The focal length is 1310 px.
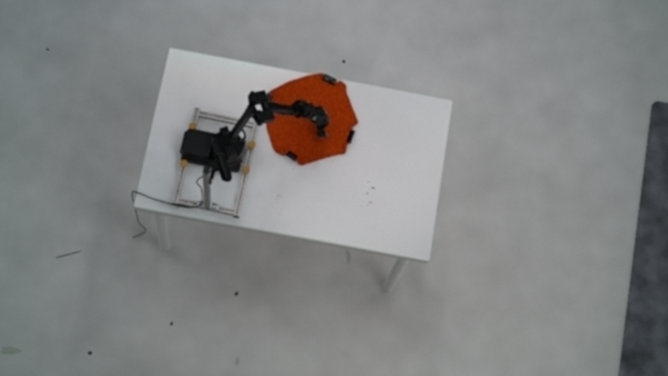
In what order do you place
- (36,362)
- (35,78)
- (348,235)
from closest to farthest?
(348,235), (36,362), (35,78)

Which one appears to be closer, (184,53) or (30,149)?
(184,53)

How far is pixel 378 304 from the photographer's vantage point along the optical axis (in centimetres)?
504.2

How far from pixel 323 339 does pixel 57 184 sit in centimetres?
119.3

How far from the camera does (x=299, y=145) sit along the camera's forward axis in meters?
4.426

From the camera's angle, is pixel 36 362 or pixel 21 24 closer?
pixel 36 362

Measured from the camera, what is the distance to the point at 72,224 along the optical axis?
5.036 m

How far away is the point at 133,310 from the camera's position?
4.959 metres

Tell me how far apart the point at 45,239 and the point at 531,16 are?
7.144 feet

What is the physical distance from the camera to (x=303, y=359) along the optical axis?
4957 millimetres

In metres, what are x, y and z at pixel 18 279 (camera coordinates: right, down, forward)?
(-1.194, 0.347, 4.957)

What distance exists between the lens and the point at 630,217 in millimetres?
5230

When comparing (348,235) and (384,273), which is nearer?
(348,235)

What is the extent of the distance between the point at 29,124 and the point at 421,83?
5.161ft

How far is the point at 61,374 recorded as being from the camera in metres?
4.866

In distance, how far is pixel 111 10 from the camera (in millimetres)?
5310

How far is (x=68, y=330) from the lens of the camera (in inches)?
193.56

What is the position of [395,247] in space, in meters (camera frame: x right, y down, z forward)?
(0.204, 0.198, 4.351)

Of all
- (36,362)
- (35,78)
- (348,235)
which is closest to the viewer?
(348,235)

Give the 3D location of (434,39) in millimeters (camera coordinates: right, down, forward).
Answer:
(413, -610, 5388)

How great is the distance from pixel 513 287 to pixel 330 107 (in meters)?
1.158

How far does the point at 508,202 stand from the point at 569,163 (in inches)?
12.09

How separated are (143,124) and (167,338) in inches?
33.97
